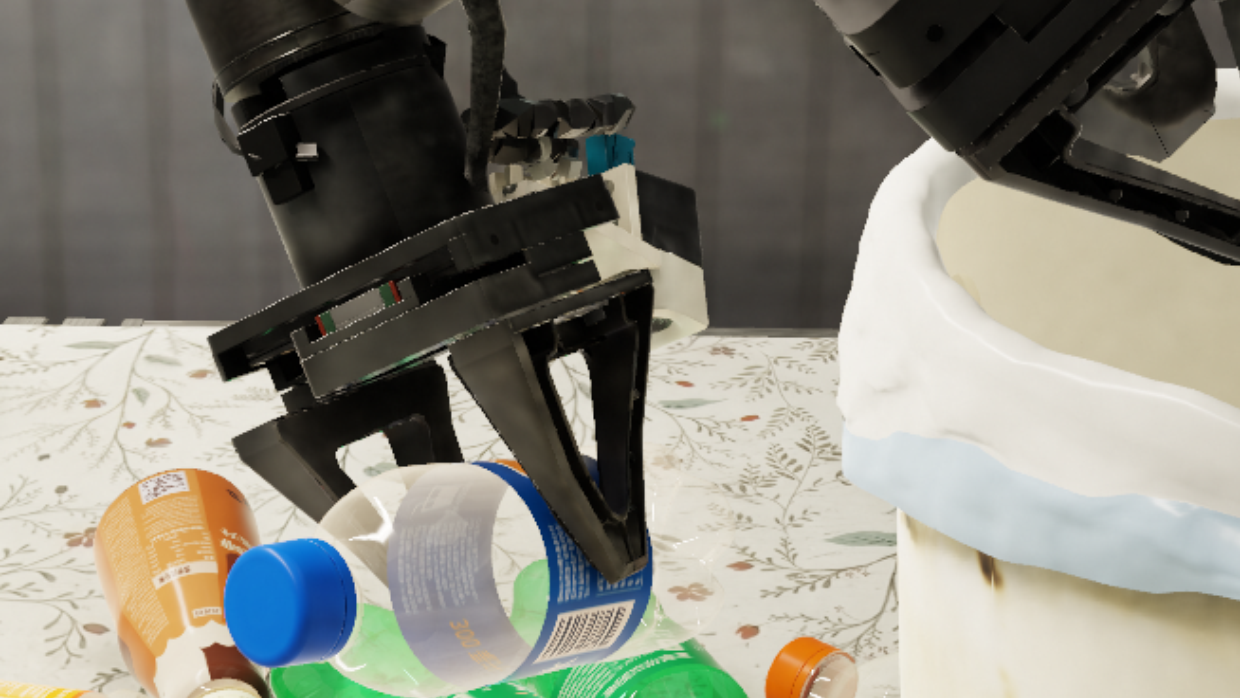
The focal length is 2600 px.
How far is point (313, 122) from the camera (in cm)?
67.9
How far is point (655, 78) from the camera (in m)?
1.347
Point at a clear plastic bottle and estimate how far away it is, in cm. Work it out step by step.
Position in the image: (473, 592)
Edges: (504, 459), (543, 673)
Span in pixels = √((543 − 504)² + (673 − 459)²) = 218 px
Physical span ≈ 5.7 cm
Depth = focal length × physical span ÷ span in pixels = 2600 × 5.7 ÷ 218 = 68.0 cm
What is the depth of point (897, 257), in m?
0.496
